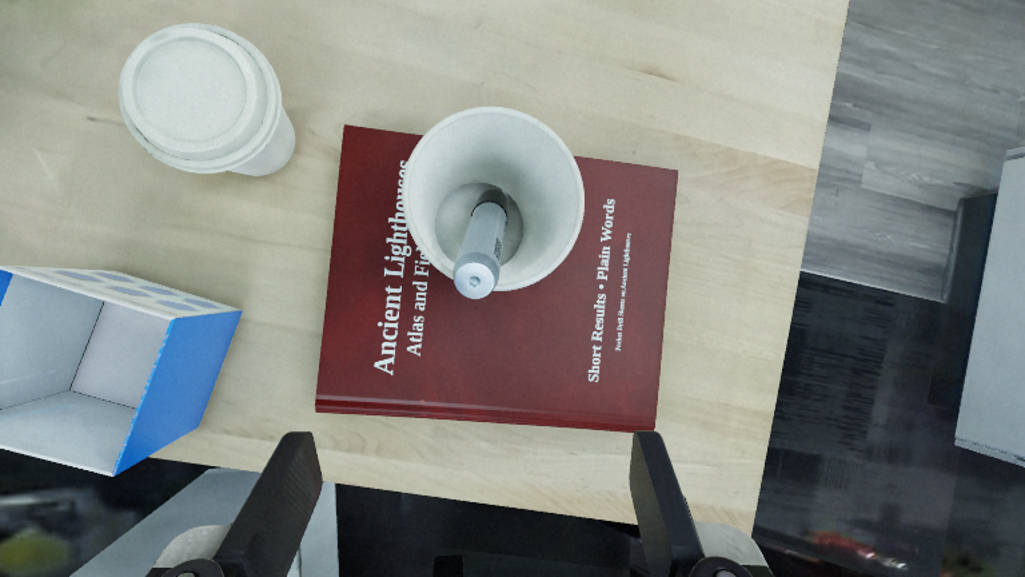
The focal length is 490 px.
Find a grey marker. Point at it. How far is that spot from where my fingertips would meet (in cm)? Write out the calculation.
Where the fingertips would meet: pixel (478, 426), depth ≈ 14.7 cm
Grey marker: pixel (478, 279), depth ≈ 20.8 cm
Ahead = object depth - fingertip depth = 20.8 - 14.7 = 6.1 cm
Right of the fingertips ≈ -0.4 cm
Down from the fingertips ≈ -4.5 cm
Distance = sqrt(ahead^2 + right^2 + down^2) = sqrt(6.1^2 + (-0.4)^2 + (-4.5)^2) = 7.6 cm
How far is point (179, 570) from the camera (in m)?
0.091
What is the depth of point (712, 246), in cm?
40.6
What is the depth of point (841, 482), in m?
1.399
